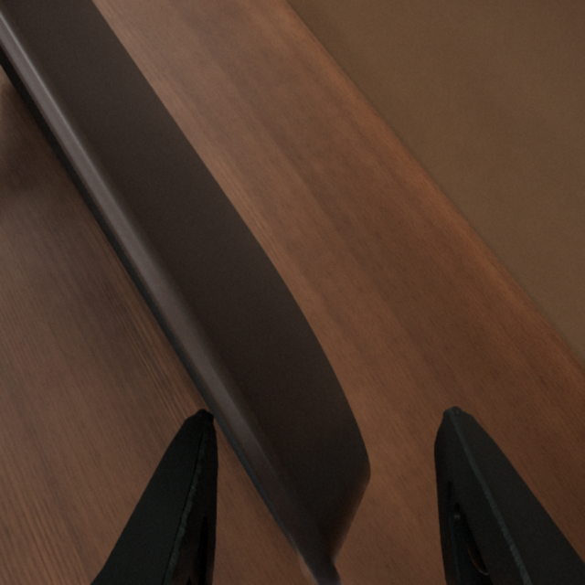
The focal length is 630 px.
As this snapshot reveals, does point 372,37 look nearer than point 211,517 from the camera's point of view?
No

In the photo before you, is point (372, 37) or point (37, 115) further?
point (372, 37)

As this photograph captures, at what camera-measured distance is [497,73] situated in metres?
0.392

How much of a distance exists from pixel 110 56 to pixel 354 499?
3.22 inches

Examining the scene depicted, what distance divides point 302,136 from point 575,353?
25.3 cm

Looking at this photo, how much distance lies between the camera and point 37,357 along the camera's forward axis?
0.368m

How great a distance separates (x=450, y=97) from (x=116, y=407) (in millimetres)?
301

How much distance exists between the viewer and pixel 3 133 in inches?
17.19

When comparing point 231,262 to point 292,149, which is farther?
point 292,149

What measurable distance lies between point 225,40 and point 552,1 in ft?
0.879

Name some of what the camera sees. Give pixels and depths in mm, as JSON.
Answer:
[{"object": "large dark grey tray", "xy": [193, 298], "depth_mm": 80}]

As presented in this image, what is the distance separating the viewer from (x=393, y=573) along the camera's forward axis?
345 millimetres

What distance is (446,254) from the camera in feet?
1.485

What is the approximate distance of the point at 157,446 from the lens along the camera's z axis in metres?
0.356

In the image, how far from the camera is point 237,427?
7.5cm

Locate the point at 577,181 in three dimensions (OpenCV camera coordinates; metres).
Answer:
(0.171, -0.067, 0.375)

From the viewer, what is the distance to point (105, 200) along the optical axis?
0.261 feet

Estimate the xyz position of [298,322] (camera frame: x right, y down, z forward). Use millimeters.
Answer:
(1, 4, 89)
